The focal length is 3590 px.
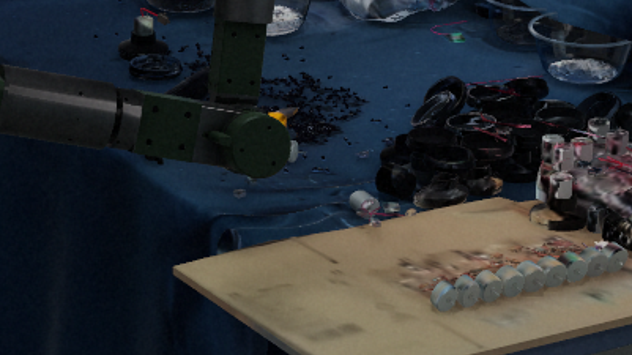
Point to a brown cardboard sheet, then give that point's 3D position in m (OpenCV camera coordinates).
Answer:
[344,295], at (0.029, 0.120, 3.638)

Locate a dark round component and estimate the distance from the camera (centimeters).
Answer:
(565,212), 382.4 centimeters

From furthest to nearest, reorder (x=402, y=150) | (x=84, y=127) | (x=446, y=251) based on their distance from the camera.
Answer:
(x=402, y=150)
(x=446, y=251)
(x=84, y=127)

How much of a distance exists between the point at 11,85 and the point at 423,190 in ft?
2.049

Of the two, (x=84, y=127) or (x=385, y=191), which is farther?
(x=385, y=191)

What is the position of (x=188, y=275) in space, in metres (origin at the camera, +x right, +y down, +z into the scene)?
(-0.131, 0.100, 3.680)

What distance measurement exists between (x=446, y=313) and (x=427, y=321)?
29 mm

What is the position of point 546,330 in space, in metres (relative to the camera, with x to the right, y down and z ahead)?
(0.229, 0.152, 3.565)

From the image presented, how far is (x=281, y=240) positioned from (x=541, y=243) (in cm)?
27.4

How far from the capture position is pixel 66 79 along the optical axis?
348.2 centimetres

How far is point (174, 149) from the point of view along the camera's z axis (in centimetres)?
351.6

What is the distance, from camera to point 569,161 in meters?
3.867

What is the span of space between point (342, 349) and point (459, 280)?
0.178m

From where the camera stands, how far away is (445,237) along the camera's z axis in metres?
3.796

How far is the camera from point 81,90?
11.408 ft

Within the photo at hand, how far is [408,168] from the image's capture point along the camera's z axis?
3967 millimetres

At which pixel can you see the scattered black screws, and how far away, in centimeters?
(320, 128), 412.1 centimeters

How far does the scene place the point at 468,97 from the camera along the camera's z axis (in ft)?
13.531

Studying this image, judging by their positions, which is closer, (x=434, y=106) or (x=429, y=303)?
(x=429, y=303)

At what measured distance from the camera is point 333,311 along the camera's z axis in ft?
11.805
